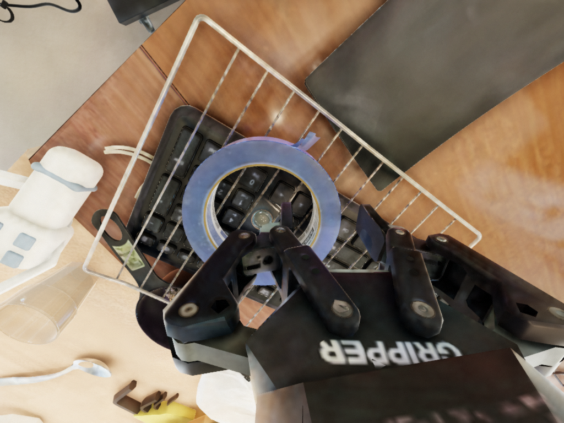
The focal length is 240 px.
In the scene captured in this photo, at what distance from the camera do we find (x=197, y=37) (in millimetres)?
166

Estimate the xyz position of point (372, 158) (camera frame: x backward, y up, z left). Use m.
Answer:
(-0.181, 0.040, -0.069)

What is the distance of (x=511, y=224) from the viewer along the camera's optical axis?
0.234 metres

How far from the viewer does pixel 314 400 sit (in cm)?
4.4

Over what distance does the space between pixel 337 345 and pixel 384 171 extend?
0.485ft

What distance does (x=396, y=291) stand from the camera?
0.085m

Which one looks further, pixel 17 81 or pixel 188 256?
pixel 17 81

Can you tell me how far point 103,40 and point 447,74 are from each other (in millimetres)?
1060

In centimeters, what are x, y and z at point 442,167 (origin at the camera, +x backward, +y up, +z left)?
(-20.8, 3.9, -14.0)

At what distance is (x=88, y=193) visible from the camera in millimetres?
189

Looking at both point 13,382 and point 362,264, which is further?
point 13,382

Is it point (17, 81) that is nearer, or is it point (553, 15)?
point (553, 15)

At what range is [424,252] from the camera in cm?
12.0

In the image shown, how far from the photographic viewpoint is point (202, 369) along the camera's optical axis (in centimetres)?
8.2

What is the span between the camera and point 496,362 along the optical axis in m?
0.041

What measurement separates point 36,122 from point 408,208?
130.0cm

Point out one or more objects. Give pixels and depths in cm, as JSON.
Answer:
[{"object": "silver spoon", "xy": [98, 369], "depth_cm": 32.1}, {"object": "blue masking tape", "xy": [277, 156], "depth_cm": 14.5}, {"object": "clear drinking glass", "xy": [53, 299], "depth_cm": 20.3}, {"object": "metal wire rack", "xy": [384, 160], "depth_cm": 17.2}]

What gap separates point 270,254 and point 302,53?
0.476 feet
